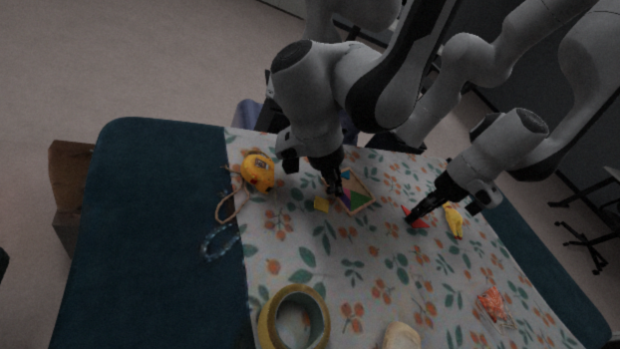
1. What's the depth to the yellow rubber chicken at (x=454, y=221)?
74.5 cm
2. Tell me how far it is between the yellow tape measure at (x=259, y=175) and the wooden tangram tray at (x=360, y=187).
29.4 cm
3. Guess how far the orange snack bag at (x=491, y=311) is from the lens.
58.9 cm
